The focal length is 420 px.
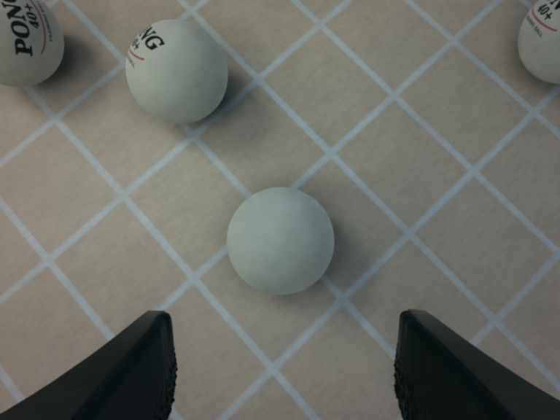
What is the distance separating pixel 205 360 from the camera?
167 millimetres

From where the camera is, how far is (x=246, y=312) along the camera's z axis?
0.561 feet

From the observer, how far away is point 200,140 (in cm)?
18.6

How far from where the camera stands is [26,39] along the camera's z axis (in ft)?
0.53

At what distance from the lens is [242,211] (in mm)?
147

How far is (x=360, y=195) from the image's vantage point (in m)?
0.18

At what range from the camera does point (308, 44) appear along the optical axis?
196mm

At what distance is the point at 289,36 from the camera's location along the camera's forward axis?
0.20 m

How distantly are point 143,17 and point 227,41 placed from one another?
0.139 ft

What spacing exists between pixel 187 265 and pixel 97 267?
0.122 ft

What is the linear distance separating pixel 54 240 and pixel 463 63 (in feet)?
0.65

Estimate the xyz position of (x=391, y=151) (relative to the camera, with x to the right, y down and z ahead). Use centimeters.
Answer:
(4.9, -2.6, 18.6)

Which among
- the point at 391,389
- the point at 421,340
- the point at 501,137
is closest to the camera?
the point at 421,340

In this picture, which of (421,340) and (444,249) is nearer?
(421,340)

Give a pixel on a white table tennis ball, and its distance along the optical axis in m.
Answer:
[184,87], 0.154 m

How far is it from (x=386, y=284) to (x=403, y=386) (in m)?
0.08

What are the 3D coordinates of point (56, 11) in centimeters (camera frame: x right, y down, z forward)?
(-10.6, -9.4, 19.8)

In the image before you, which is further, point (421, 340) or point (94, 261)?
point (94, 261)
